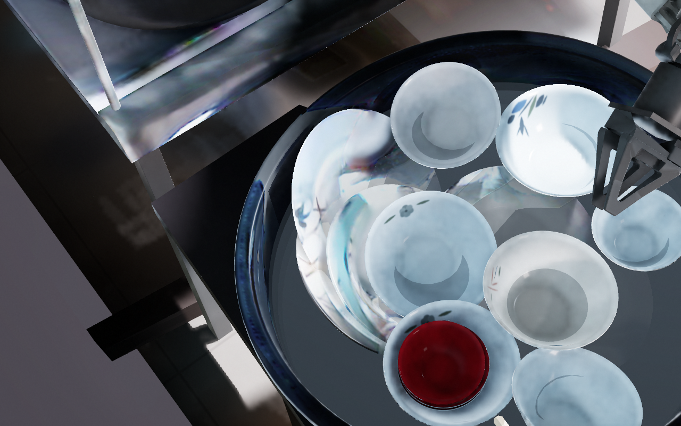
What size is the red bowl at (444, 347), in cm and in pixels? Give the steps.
Physical span ≈ 9.4 cm
Edges: (397, 362), (485, 362)
Apparent span = 485 - 397 = 88 px
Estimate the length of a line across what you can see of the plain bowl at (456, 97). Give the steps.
Physical span ≈ 13.6 cm
Edges: (395, 140), (495, 90)
Apparent span = √((495 - 395)² + (140 - 90)²) = 112 px
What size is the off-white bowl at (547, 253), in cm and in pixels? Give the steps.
Physical span ≈ 15.0 cm
Edges: (489, 259), (612, 321)
Apparent span = √((612 - 489)² + (321 - 259)²) = 138 px
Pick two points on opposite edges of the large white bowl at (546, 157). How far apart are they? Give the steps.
Physical span ≈ 13.9 cm
Edges: (536, 191), (564, 84)
Apparent span = √((564 - 536)² + (191 - 84)²) = 111 px
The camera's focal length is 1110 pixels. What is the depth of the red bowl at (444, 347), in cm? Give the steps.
Depth = focal length × physical span / apparent span = 1110 × 9.4 / 88 = 118.6 cm
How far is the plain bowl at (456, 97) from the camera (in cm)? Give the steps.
Depth = focal length × physical span / apparent span = 1110 × 13.6 / 112 = 134.8 cm
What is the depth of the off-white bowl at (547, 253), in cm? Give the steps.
Depth = focal length × physical span / apparent span = 1110 × 15.0 / 138 = 120.7 cm
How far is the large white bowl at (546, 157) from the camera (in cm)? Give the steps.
Depth = focal length × physical span / apparent span = 1110 × 13.9 / 111 = 139.0 cm
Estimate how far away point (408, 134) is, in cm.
138.2
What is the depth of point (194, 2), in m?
1.45
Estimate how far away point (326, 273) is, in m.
1.27
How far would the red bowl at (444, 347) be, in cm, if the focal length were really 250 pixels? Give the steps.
Depth = focal length × physical span / apparent span = 250 × 9.4 / 88 = 26.7 cm
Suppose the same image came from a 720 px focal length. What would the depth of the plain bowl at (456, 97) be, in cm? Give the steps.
Depth = focal length × physical span / apparent span = 720 × 13.6 / 112 = 87.4 cm
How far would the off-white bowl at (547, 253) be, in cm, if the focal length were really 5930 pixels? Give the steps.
Depth = focal length × physical span / apparent span = 5930 × 15.0 / 138 = 644.6 cm
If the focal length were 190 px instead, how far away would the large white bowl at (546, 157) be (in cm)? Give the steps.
Depth = focal length × physical span / apparent span = 190 × 13.9 / 111 = 23.8 cm
